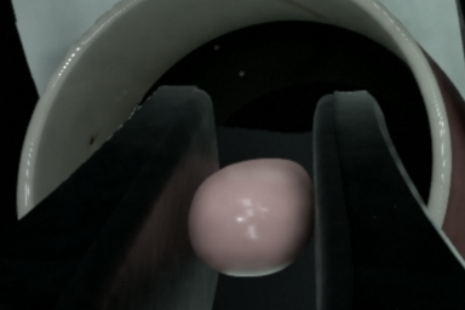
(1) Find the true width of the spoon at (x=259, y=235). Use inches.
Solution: 0.5 inches
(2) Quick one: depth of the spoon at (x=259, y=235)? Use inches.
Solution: 2.8 inches
